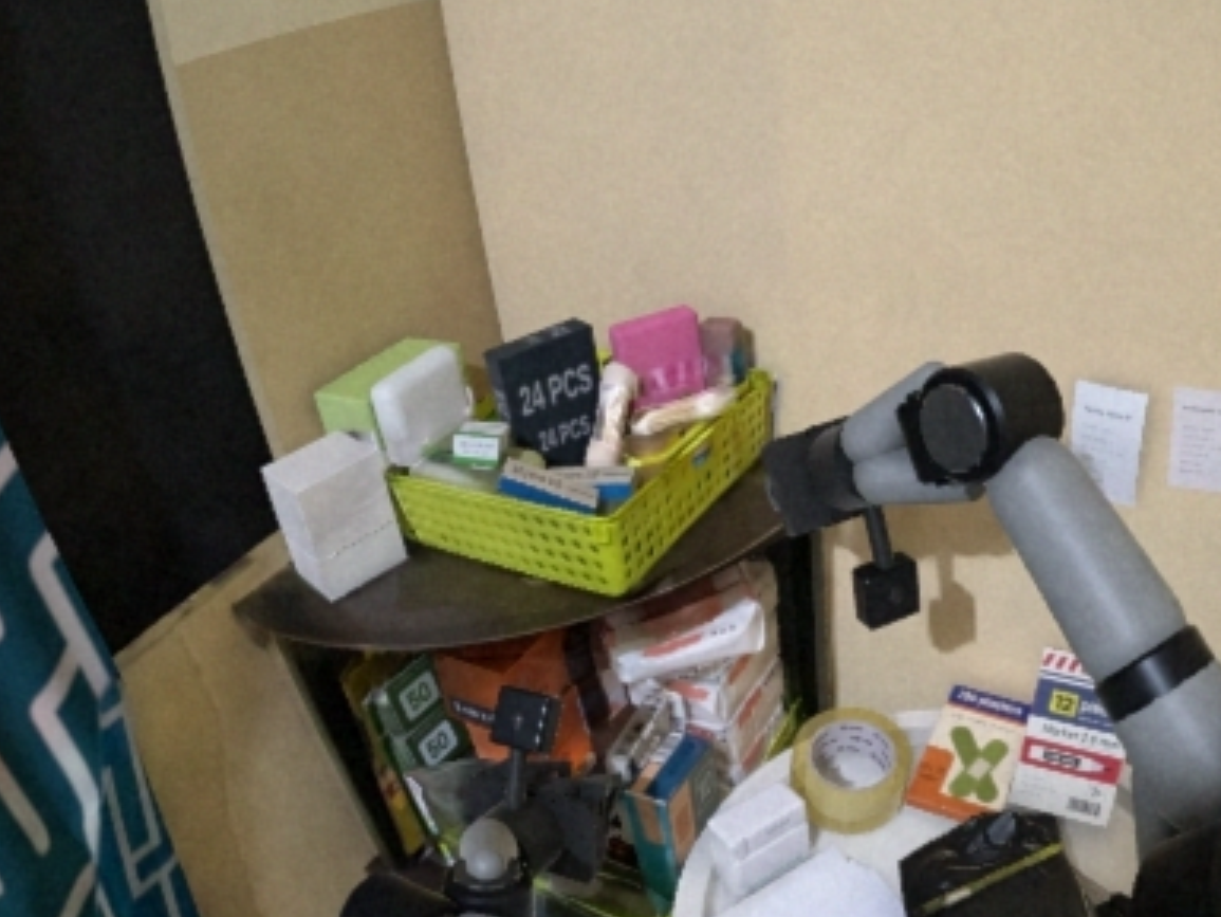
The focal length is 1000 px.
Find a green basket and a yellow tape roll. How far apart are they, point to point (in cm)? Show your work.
Green basket: pixel (604, 550), depth ≈ 70.8 cm
Yellow tape roll: pixel (873, 731), depth ≈ 89.6 cm
Offset in the image plane ≈ 27.2 cm
Depth offset = 89.6 − 70.8 = 18.8 cm
Total distance = √(offset in the image plane² + depth offset²) = √(27.2² + 18.8²) = 33.1 cm
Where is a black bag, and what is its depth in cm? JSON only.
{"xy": [1041, 905], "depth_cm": 71.8}
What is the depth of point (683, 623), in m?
0.807
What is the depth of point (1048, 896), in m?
0.727
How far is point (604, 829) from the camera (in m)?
0.707
